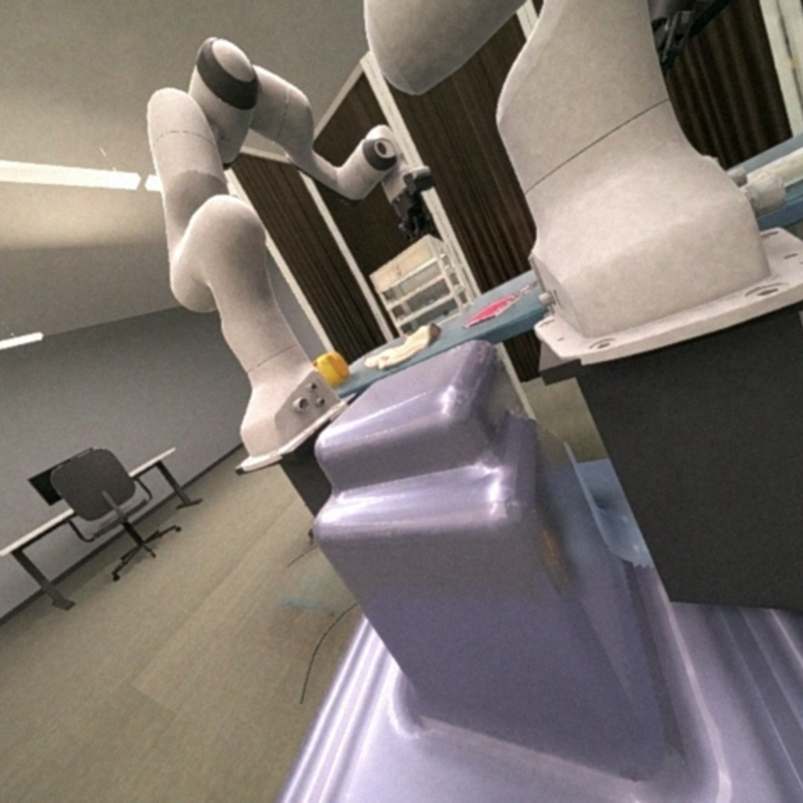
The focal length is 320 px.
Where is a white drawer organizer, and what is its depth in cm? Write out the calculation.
Position in the image: (398, 271)
Edge pixels: (384, 306), (458, 269)
Size in the image = sqrt((458 - 384)^2 + (306 - 269)^2) = 83 px
True size ≈ 25.2 cm
Distance = focal length * true size / size in the image = 320 * 25.2 / 83 = 97.2 cm
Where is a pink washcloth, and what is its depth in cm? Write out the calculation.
Position in the image: (420, 336)
Edge pixels: (370, 368), (440, 328)
Size in the image = sqrt((440 - 370)^2 + (368 - 328)^2) = 81 px
True size ≈ 20.4 cm
Distance = focal length * true size / size in the image = 320 * 20.4 / 81 = 80.6 cm
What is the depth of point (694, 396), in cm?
27.9
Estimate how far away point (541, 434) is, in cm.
35.1
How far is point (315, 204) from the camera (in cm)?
166.5
